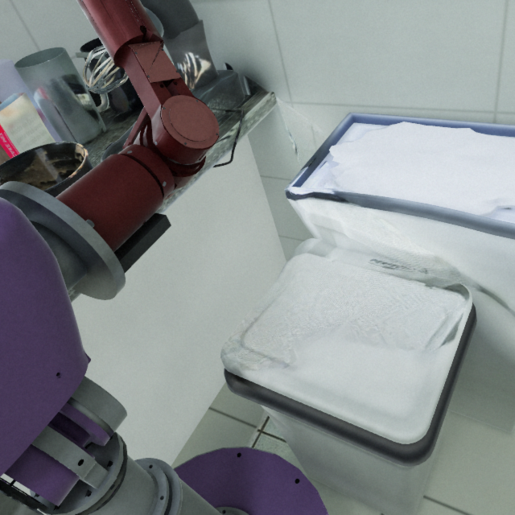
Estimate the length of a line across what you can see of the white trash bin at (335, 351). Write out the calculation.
Real size ~ 47.2 cm
Edge pixels: (230, 335), (448, 407)
Size in the image = sqrt((448 - 230)**2 + (407 - 335)**2) = 230 px
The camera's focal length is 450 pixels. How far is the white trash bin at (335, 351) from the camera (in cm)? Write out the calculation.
Distance = focal length * real size / size in the image = 450 * 47.2 / 230 = 92.3 cm
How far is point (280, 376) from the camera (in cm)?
90.1
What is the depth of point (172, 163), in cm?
63.0
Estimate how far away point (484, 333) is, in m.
1.117
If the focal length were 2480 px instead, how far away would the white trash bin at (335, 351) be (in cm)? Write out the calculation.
Distance = focal length * real size / size in the image = 2480 * 47.2 / 230 = 508.9 cm
